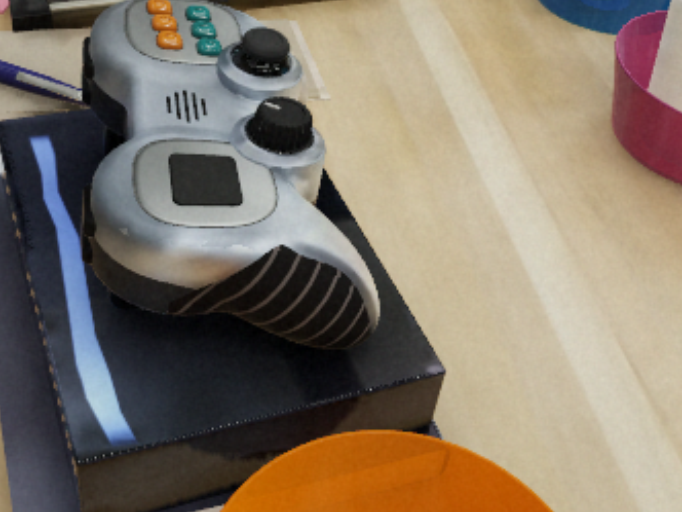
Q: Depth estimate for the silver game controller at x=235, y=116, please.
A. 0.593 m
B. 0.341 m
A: B. 0.341 m
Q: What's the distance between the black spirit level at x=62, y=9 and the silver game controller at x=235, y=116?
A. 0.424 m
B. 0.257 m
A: B. 0.257 m
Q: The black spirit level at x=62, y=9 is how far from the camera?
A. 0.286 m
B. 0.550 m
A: B. 0.550 m
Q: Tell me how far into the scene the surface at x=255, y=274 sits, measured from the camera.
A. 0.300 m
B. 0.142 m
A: A. 0.300 m
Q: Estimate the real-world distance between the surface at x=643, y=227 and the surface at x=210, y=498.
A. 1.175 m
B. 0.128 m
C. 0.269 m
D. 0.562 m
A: C. 0.269 m
